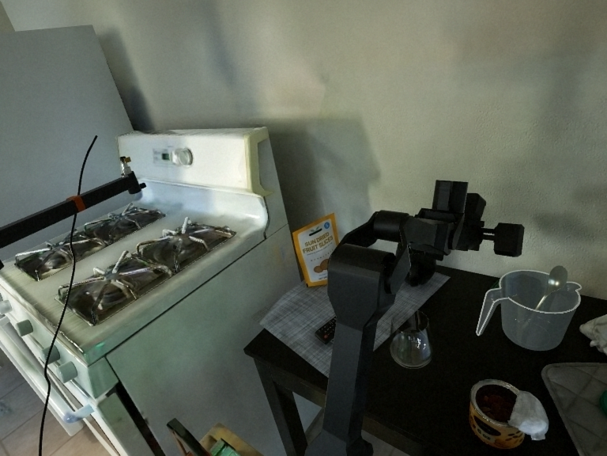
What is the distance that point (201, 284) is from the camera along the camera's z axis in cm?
88.8

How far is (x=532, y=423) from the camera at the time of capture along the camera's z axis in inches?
20.86

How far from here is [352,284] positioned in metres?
0.400

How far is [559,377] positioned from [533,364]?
0.175ft

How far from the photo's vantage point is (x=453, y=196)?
635mm

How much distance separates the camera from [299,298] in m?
0.987

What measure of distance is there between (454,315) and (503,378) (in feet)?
0.599

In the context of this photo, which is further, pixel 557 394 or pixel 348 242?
pixel 557 394

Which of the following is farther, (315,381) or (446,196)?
(315,381)

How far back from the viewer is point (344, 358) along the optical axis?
41.5cm

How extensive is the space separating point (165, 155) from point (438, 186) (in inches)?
35.79

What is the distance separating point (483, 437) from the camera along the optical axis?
576mm

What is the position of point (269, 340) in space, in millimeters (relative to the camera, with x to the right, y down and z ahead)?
(-85, 277, 868)

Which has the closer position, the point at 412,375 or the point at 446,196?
the point at 446,196

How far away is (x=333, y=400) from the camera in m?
0.423

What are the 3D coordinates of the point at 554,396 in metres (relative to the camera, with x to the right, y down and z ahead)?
(0.433, 0.290, 0.609)

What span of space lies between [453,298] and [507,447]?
372 mm

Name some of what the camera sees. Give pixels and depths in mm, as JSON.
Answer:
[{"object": "opened can", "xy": [477, 421], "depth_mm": 573}, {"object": "silver spoon", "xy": [558, 273], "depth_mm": 708}, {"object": "clear jug", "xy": [548, 326], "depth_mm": 659}, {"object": "clear glass", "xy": [410, 354], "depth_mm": 685}]
